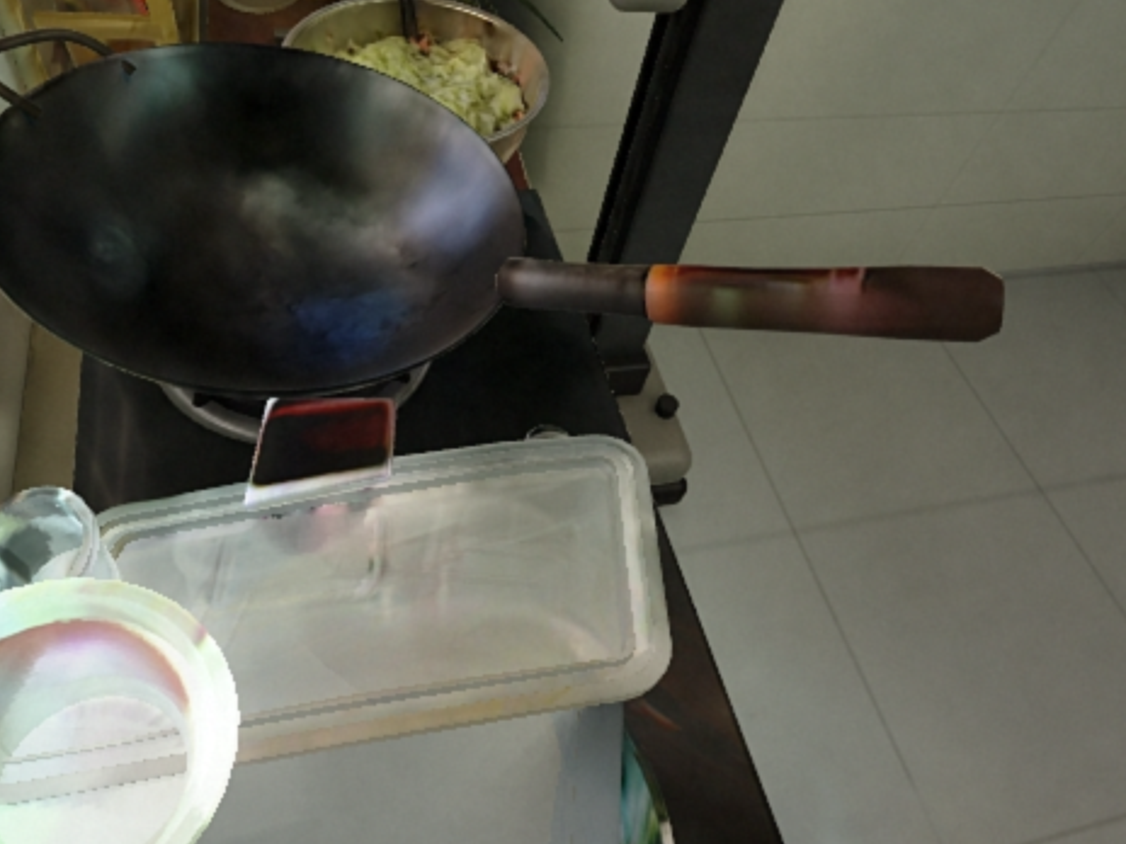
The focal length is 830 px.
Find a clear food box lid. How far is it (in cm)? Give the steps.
Position in the image: (370, 563)
Edge pixels: (354, 398), (413, 734)
Size in the image = √((413 − 354)² + (734 − 398)²) = 341 px
Physical size ≈ 13.8 cm
Distance from the camera = focal length × physical size ÷ size in the image = 830 × 13.8 ÷ 341 = 33.6 cm
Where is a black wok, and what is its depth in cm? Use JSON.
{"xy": [129, 260], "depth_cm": 57.7}
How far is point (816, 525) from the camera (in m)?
1.66
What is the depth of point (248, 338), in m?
0.58
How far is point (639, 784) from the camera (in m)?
0.40
